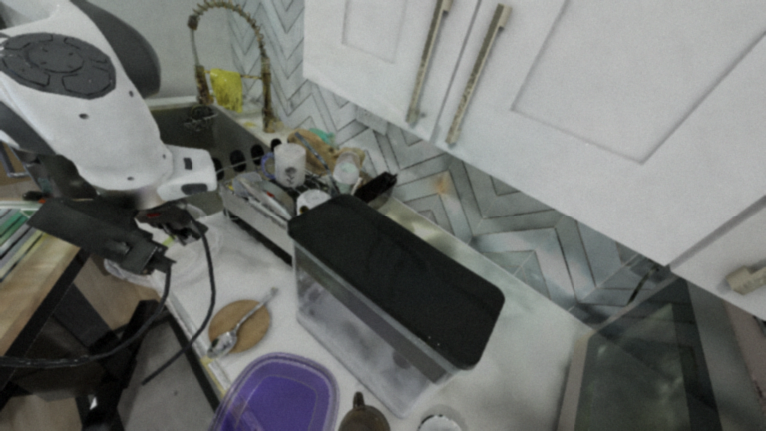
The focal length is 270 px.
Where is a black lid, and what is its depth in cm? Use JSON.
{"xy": [423, 290], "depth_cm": 32.8}
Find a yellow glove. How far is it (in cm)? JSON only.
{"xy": [225, 85], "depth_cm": 91.8}
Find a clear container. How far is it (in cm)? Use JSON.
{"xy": [360, 340], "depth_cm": 39.0}
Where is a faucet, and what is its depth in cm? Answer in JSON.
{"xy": [266, 93], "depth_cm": 99.2}
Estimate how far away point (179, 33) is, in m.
1.04
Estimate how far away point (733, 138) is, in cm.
21.9
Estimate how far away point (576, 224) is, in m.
0.60
